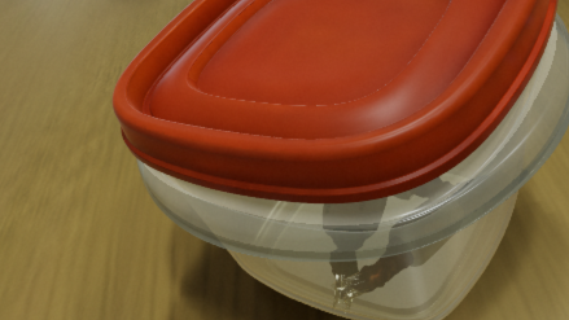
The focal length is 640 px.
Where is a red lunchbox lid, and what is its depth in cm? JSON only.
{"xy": [386, 11], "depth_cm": 18.2}
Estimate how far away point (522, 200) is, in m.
0.216
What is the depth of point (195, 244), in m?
0.255
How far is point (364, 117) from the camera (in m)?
0.144
